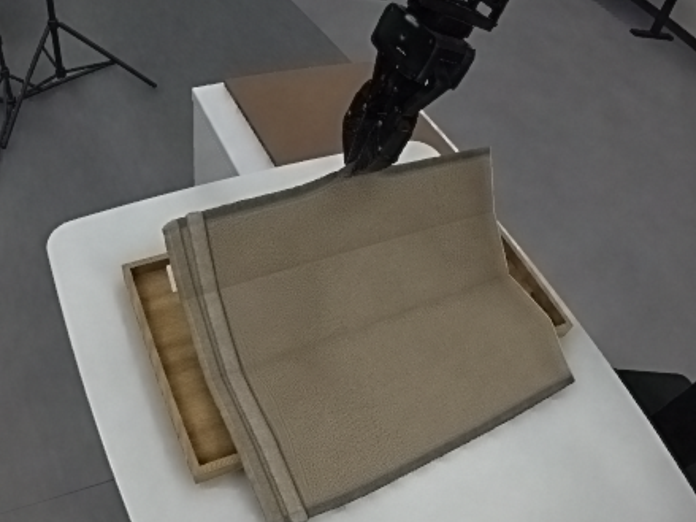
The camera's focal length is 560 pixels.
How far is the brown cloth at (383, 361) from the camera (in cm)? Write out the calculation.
Physical size ~ 31.2 cm
Opposite edges: (317, 179), (421, 466)
Apparent size = sqrt((421 - 317)**2 + (466 - 179)**2) = 305 px
Distance from the camera = focal length * physical size / apparent size = 560 * 31.2 / 305 = 57.3 cm
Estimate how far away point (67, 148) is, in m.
1.85
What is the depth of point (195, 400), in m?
0.55
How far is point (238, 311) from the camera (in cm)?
56.1
